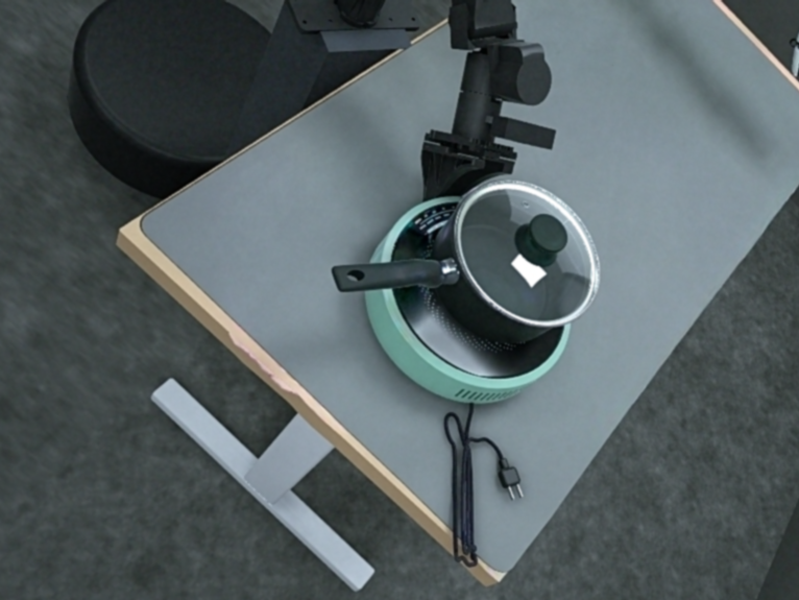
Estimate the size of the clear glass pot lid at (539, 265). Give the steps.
True span ~ 19.7 cm
Opposite edges: (468, 194), (585, 311)
Span in the image = sqrt((585 - 468)**2 + (311 - 194)**2) = 165 px
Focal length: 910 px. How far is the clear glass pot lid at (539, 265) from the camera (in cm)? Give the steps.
Distance from the camera = focal length * true span / span in the image = 910 * 19.7 / 165 = 108.6 cm
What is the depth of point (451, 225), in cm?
105.4
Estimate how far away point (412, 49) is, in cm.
135.7
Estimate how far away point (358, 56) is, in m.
1.324
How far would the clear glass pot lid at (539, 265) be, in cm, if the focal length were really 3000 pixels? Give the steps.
Distance from the camera = focal length * true span / span in the image = 3000 * 19.7 / 165 = 358.2 cm
